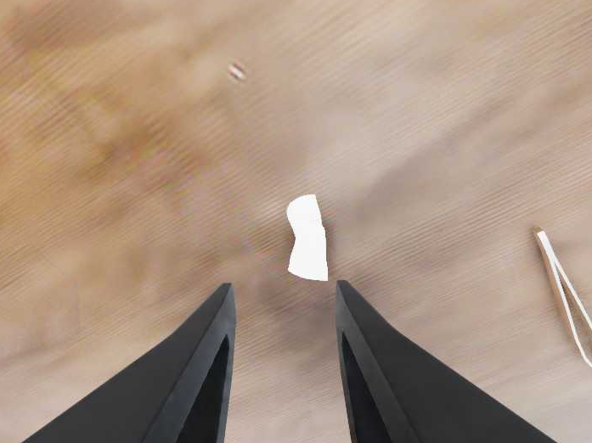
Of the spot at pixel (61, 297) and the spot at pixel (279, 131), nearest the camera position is the spot at pixel (279, 131).
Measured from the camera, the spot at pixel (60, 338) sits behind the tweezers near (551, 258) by 23 mm.
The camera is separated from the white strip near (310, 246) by 121 mm.
